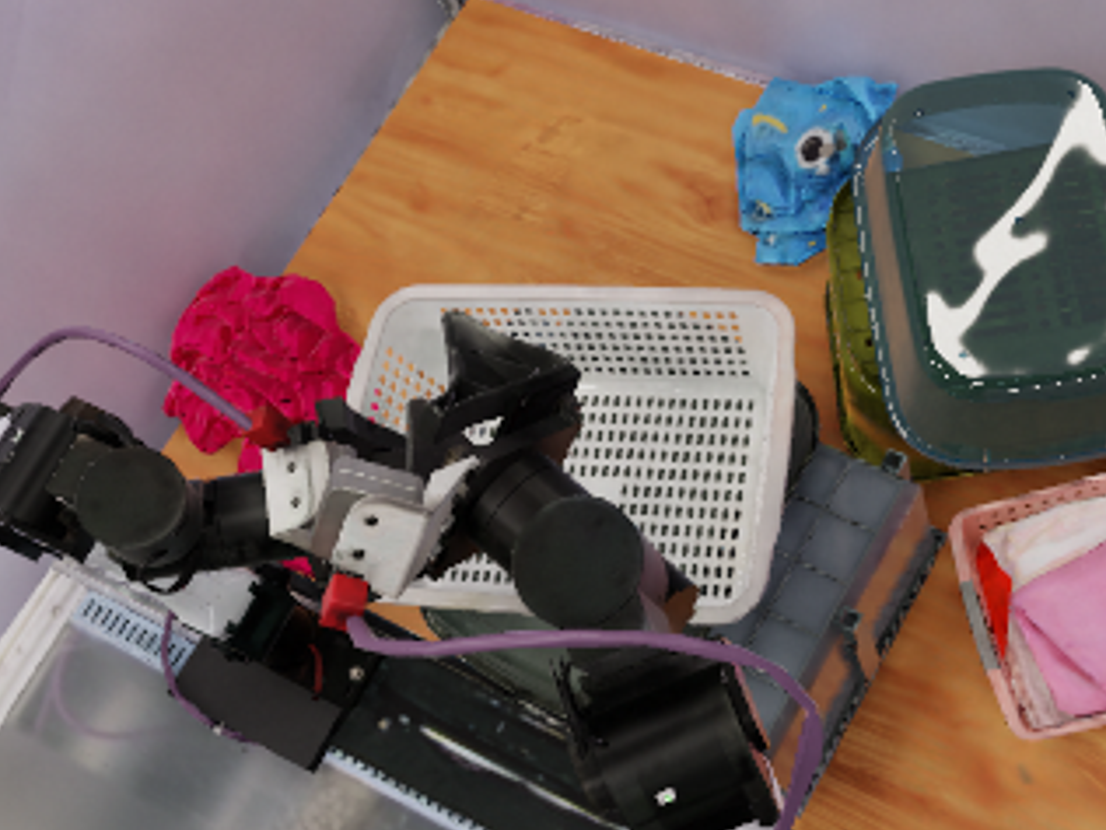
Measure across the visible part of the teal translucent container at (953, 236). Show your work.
Physical size ≈ 34.3 cm
Edge pixels: (978, 73), (1049, 464)
Size in the image = √((1049 − 978)² + (464 − 73)²) = 397 px
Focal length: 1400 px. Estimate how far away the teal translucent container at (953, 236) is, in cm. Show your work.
Distance = focal length × physical size ÷ size in the image = 1400 × 34.3 ÷ 397 = 121.0 cm
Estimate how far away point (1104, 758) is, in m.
1.205
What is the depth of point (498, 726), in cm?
132.2
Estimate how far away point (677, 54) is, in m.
1.618
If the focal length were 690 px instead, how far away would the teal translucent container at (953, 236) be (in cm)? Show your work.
Distance = focal length × physical size ÷ size in the image = 690 × 34.3 ÷ 397 = 59.6 cm
